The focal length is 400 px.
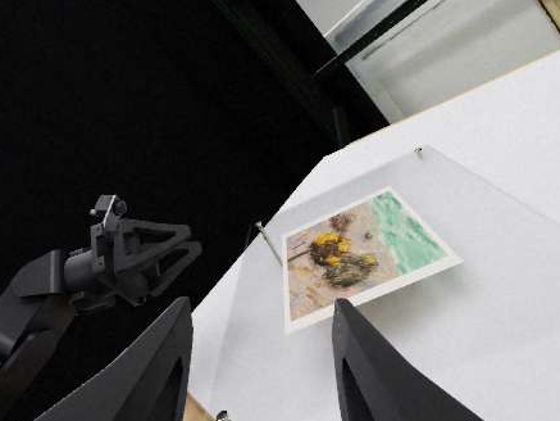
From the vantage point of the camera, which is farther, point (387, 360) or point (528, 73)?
point (528, 73)

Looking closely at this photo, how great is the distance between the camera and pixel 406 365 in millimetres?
74

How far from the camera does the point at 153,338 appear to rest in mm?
81

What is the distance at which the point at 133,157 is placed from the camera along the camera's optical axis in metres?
1.539

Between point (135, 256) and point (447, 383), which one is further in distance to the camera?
point (135, 256)

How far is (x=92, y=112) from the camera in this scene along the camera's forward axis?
4.771 feet

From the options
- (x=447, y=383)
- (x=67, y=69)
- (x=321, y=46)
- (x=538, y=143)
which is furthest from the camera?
(x=321, y=46)

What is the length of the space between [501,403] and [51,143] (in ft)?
4.990

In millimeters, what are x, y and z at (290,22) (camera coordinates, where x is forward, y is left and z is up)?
(1632, -38, 776)

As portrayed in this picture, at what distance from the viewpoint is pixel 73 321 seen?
1343 mm

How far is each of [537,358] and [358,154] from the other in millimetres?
502

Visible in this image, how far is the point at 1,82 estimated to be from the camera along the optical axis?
50.57 inches

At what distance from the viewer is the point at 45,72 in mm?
1370

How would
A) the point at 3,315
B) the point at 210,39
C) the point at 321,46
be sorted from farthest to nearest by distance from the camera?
the point at 210,39 → the point at 321,46 → the point at 3,315

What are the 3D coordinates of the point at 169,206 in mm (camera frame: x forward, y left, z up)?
(1589, 450, 20)

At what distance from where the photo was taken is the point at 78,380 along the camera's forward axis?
131.7cm

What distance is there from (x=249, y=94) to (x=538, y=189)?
165.1 cm

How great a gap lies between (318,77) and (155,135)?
0.725 meters

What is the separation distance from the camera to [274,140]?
1.960 meters

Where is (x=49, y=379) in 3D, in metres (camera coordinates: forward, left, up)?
(1.276, 0.760, -0.552)

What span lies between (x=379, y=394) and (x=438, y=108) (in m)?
0.576

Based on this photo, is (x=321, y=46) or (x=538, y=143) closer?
(x=538, y=143)

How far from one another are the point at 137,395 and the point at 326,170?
0.701 meters
